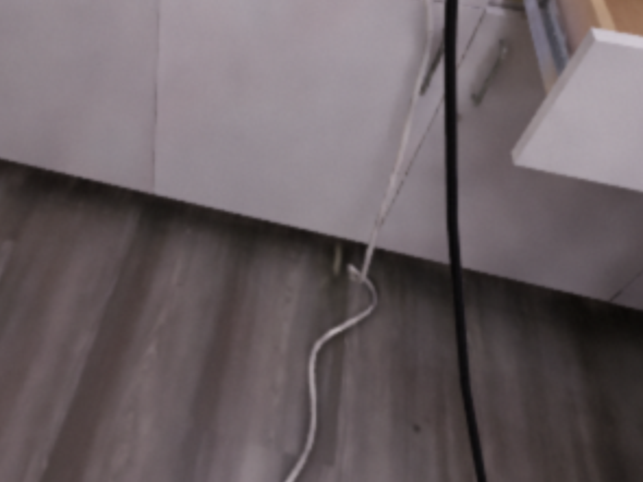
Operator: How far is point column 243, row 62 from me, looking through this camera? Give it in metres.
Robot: 0.946 m.
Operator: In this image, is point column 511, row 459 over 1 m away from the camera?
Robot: Yes.
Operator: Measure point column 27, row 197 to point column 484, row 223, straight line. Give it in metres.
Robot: 0.933 m.
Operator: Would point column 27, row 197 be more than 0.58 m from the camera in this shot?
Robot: Yes.
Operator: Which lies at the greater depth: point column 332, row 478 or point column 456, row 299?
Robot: Point column 332, row 478.
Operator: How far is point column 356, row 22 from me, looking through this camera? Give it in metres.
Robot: 0.878 m.
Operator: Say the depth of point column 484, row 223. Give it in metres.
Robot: 1.203 m.
